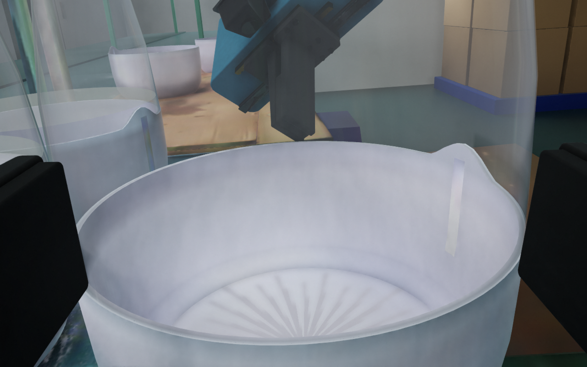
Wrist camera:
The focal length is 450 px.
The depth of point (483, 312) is 0.117 m.
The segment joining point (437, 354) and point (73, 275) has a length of 0.086 m.
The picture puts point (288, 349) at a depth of 0.101 m.
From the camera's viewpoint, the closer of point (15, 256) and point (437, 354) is point (15, 256).
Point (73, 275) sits 0.071 m from the camera.
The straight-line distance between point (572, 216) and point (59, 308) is 0.073 m.
